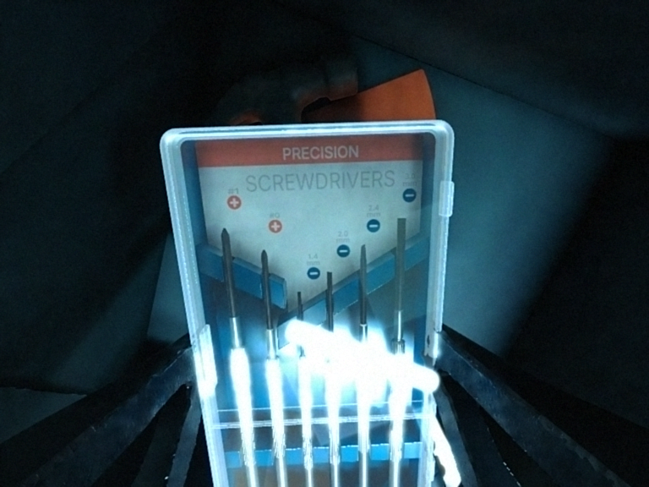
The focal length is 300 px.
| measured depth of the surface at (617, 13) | 62 mm. |
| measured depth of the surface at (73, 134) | 70 mm. |
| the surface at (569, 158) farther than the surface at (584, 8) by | 63 mm. |
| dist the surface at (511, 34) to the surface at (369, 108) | 50 mm. |
